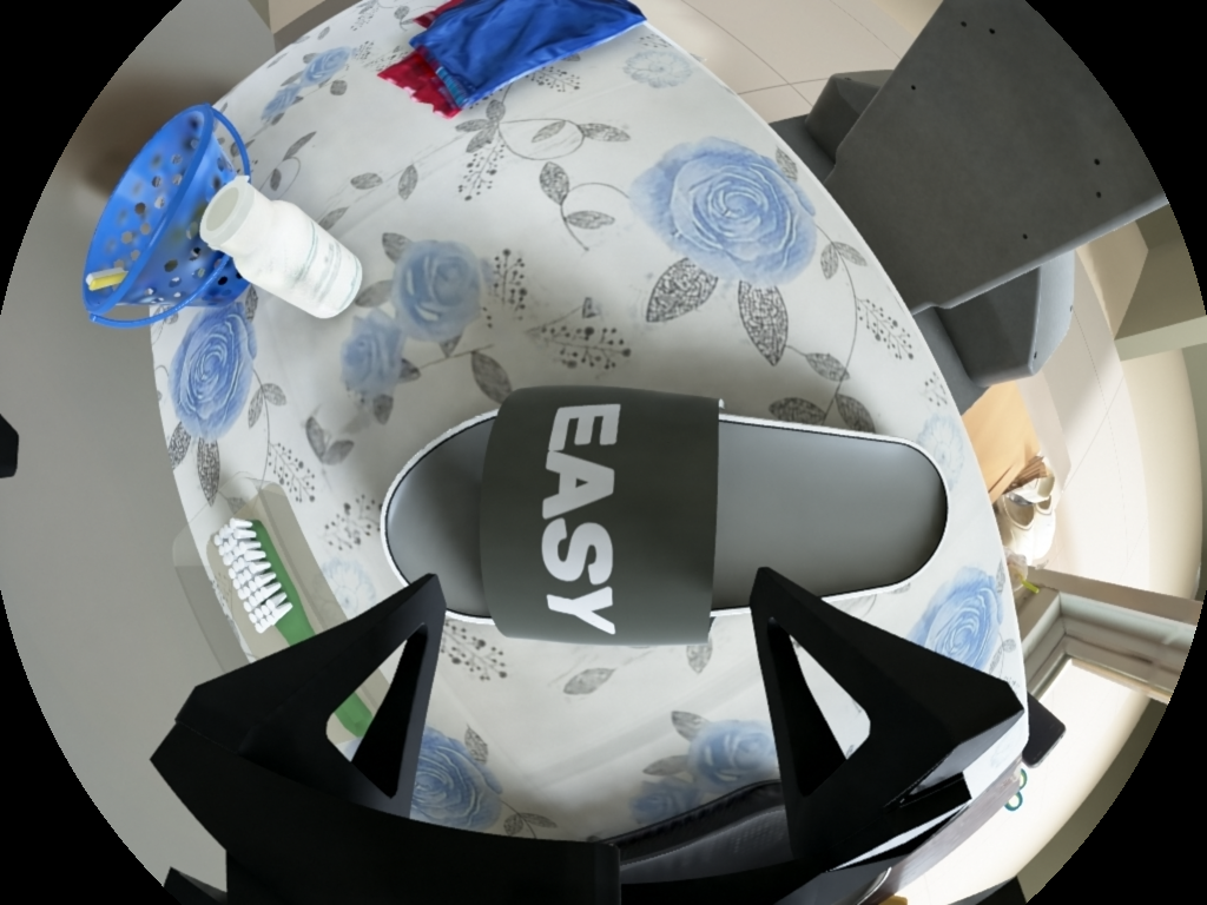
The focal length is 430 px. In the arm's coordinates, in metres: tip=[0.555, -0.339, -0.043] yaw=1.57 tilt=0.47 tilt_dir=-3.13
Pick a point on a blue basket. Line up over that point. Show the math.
Blue basket: pixel (197, 195)
Where the gripper would land: (596, 580)
Offset right in the picture ≈ -0.213 m
Offset up in the picture ≈ 0.175 m
Picture right, in the arm's axes = (cos(yaw), sin(yaw)) = (cos(1.57), sin(1.57)) = (0.001, 1.000)
Picture up, in the arm's axes = (-sin(yaw), cos(yaw)) = (-1.000, 0.001)
Move = offset right × picture right + offset up × picture up = -0.213 × (0.001, 1.000) + 0.175 × (-1.000, 0.001) = (-0.175, -0.213) m
New position = tip + move = (0.555, -0.339) + (-0.175, -0.213) = (0.380, -0.552) m
Distance to move = √((-0.175)² + (-0.213)²) = 0.276 m
Lined up to begin with (within 0.02 m)? 0.276 ≥ 0.02, so no
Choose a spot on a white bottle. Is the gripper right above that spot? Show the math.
White bottle: pixel (299, 242)
Where the gripper would land: (596, 580)
Offset right in the picture ≈ -0.138 m
Offset up in the picture ≈ 0.137 m
Picture right, in the arm's axes = (cos(yaw), sin(yaw)) = (cos(1.57), sin(1.57)) = (0.001, 1.000)
Picture up, in the arm's axes = (-sin(yaw), cos(yaw)) = (-1.000, 0.001)
Move = offset right × picture right + offset up × picture up = -0.138 × (0.001, 1.000) + 0.137 × (-1.000, 0.001) = (-0.137, -0.138) m
New position = tip + move = (0.555, -0.339) + (-0.137, -0.138) = (0.418, -0.477) m
Distance to move = √((-0.137)² + (-0.138)²) = 0.194 m
Lined up (within 0.02 m)? 0.194 ≥ 0.02, so no
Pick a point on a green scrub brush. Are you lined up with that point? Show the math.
Green scrub brush: pixel (270, 583)
Where the gripper would land: (596, 580)
Offset right in the picture ≈ -0.196 m
Offset up in the picture ≈ -0.037 m
Picture right, in the arm's axes = (cos(yaw), sin(yaw)) = (cos(1.57), sin(1.57)) = (0.001, 1.000)
Picture up, in the arm's axes = (-sin(yaw), cos(yaw)) = (-1.000, 0.001)
Move = offset right × picture right + offset up × picture up = -0.196 × (0.001, 1.000) + (-0.037) × (-1.000, 0.001) = (0.037, -0.196) m
New position = tip + move = (0.555, -0.339) + (0.037, -0.196) = (0.592, -0.535) m
Distance to move = √(0.037² + (-0.196)²) = 0.199 m
Lined up (within 0.02 m)? 0.199 ≥ 0.02, so no
